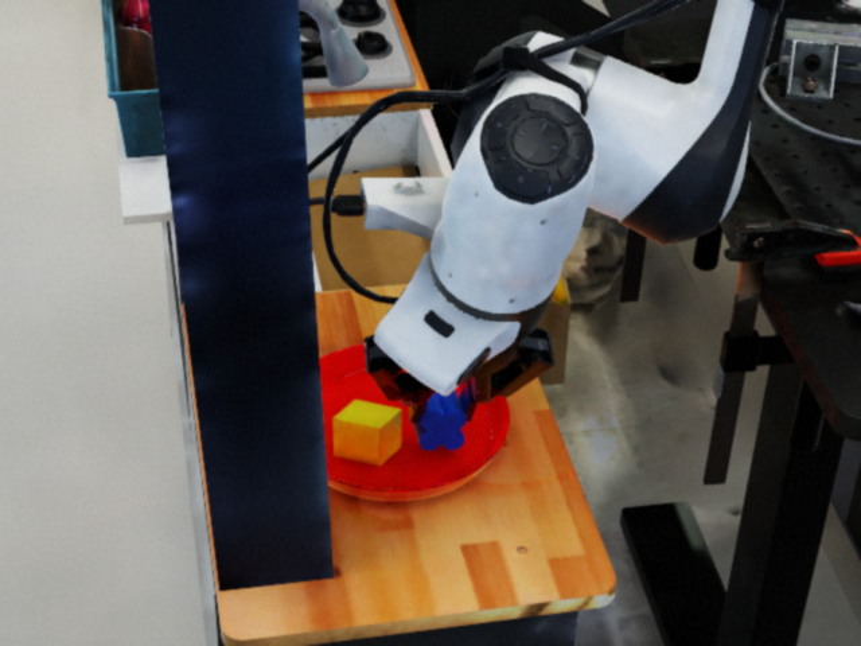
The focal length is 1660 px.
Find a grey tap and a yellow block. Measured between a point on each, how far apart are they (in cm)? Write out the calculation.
Grey tap: at (337, 43), depth ~ 149.5 cm
Yellow block: at (361, 427), depth ~ 126.8 cm
Gap in the image plane ~ 33.3 cm
Depth gap = 149.5 - 126.8 = 22.7 cm
Total distance = sqrt(gap in the image plane**2 + depth gap**2) = sqrt(33.3**2 + 22.7**2) = 40.3 cm
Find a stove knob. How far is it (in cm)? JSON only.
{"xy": [373, 38], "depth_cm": 179.3}
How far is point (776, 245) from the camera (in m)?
1.26
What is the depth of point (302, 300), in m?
1.04
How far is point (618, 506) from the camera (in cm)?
208.0
